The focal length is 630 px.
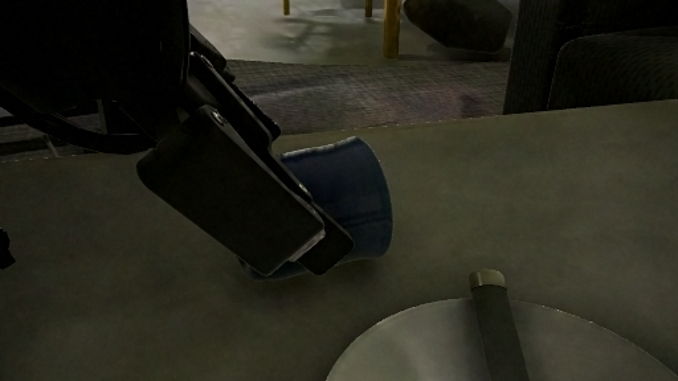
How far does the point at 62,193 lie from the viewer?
379 mm

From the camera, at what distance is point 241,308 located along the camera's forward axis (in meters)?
0.29

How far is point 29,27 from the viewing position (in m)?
0.17

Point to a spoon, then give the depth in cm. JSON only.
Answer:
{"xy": [499, 328], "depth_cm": 24.3}

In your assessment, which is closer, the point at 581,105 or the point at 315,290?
the point at 315,290

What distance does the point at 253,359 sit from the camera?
10.30 inches

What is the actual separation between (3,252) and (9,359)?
8.9 cm

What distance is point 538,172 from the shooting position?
1.367ft

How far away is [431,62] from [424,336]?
1.90 meters

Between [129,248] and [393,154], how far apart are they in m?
0.19

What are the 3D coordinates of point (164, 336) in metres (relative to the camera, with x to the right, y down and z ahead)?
(-0.075, 0.063, 0.272)

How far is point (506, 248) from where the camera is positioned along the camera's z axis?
0.34 metres

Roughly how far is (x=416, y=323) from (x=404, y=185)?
14.6 cm

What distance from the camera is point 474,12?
205.7 cm

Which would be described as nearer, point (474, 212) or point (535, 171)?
point (474, 212)

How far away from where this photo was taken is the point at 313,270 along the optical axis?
259 mm

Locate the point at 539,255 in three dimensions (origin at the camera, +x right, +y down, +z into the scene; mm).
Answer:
(106, 35, 332)

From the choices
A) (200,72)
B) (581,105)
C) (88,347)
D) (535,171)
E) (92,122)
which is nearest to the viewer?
(200,72)
